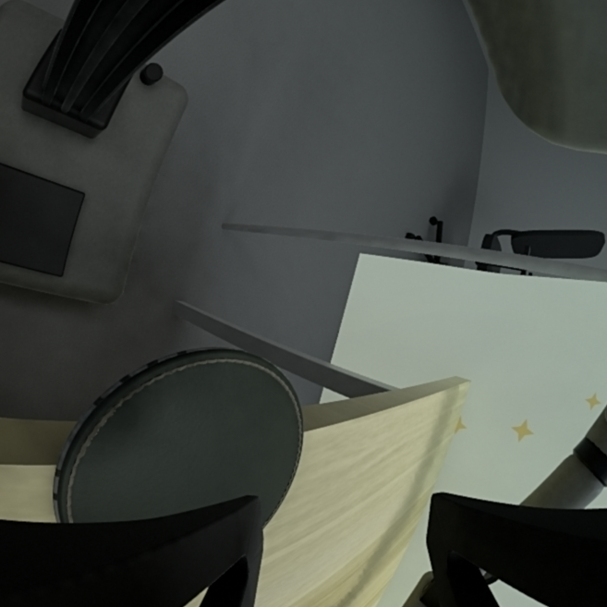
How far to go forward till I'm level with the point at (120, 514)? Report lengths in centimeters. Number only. 1.1
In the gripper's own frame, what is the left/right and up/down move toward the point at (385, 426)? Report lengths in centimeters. right: 3.4 / down: 3.2
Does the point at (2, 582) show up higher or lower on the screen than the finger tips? lower
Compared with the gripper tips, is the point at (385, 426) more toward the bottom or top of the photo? top
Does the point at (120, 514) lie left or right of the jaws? left
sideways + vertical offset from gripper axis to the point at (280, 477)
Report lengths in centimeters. left: 2.5 / down: 2.5
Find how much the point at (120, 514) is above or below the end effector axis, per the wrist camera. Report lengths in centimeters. down: 1.5
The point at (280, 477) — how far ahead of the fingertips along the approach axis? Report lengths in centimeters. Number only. 7.0
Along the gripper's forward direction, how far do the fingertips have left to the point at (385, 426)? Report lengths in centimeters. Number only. 16.1
